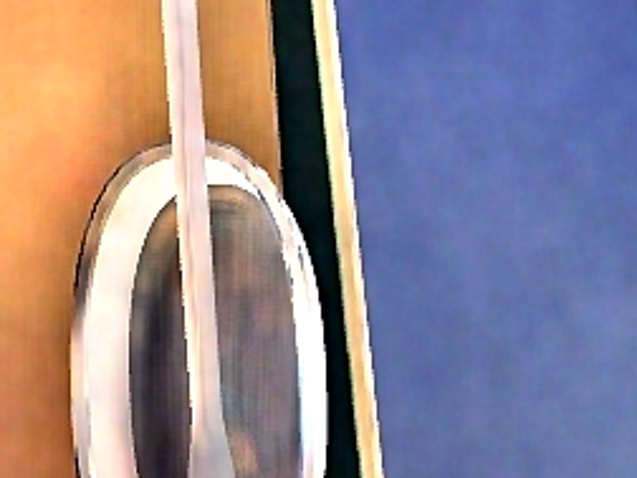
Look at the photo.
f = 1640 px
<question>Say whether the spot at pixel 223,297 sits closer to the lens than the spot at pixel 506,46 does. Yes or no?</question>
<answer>yes</answer>
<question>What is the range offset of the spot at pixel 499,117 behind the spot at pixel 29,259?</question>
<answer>78.6 cm</answer>
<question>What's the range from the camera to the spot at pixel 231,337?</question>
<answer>18.9 cm</answer>
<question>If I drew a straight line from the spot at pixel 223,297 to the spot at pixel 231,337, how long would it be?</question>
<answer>0.5 cm</answer>
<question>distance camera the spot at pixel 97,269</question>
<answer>16.6 cm</answer>
